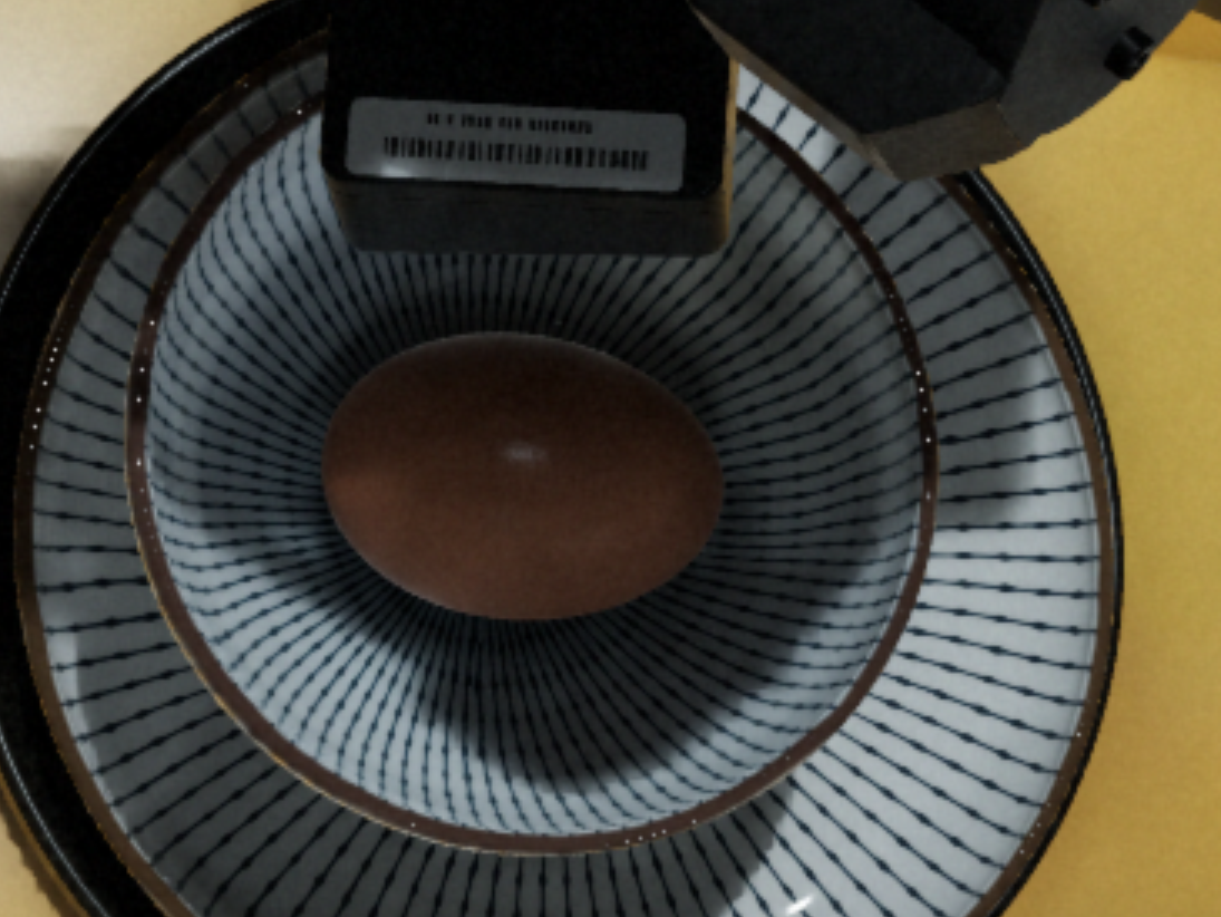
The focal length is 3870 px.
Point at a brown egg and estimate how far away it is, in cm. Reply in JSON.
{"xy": [593, 440], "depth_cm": 55.9}
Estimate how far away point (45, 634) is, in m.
0.609
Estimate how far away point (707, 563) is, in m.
0.596
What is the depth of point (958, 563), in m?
0.663
